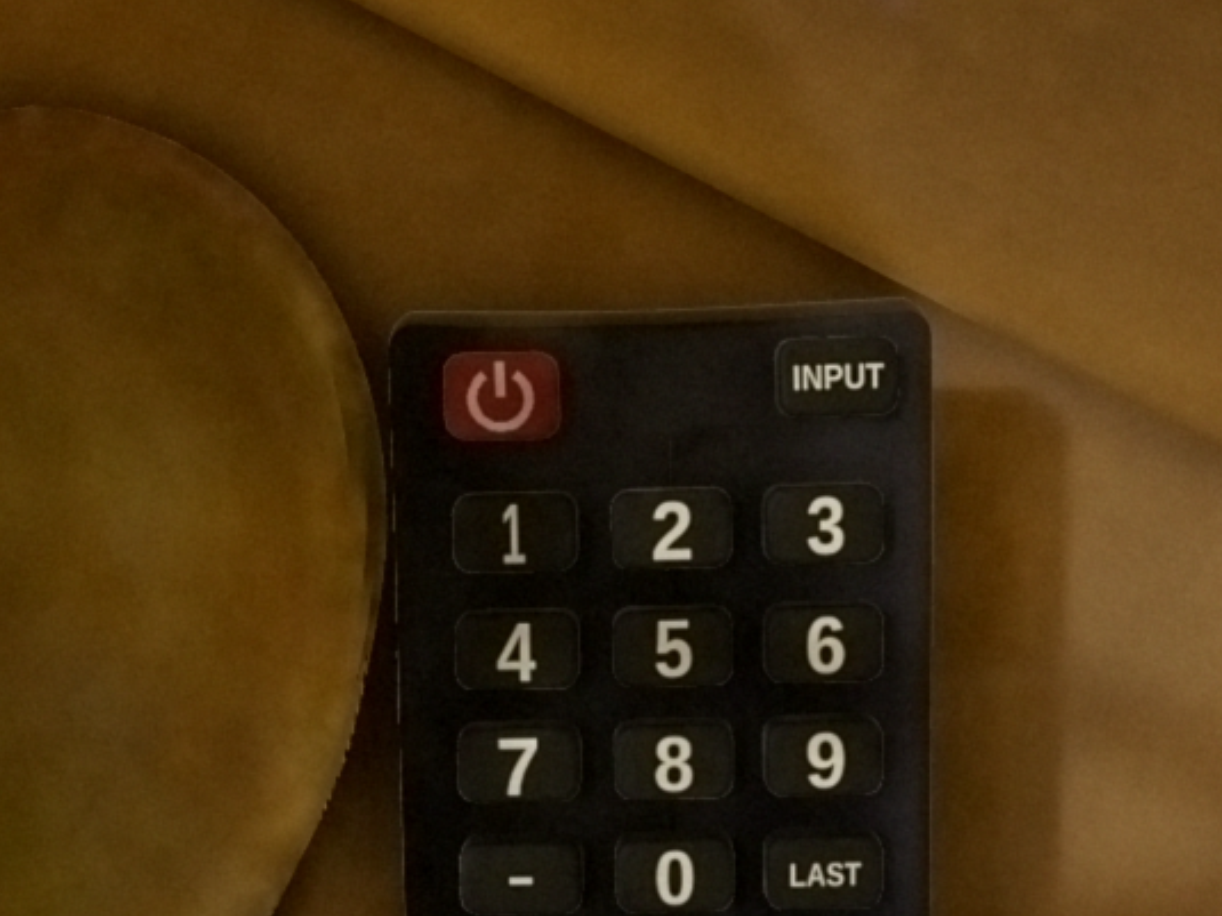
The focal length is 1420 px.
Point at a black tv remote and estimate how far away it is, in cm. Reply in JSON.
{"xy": [652, 549], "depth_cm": 10.8}
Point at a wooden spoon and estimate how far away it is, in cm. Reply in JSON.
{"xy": [97, 768], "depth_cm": 12.7}
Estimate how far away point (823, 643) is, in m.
0.108
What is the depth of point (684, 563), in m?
0.108
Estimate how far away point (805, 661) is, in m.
0.108
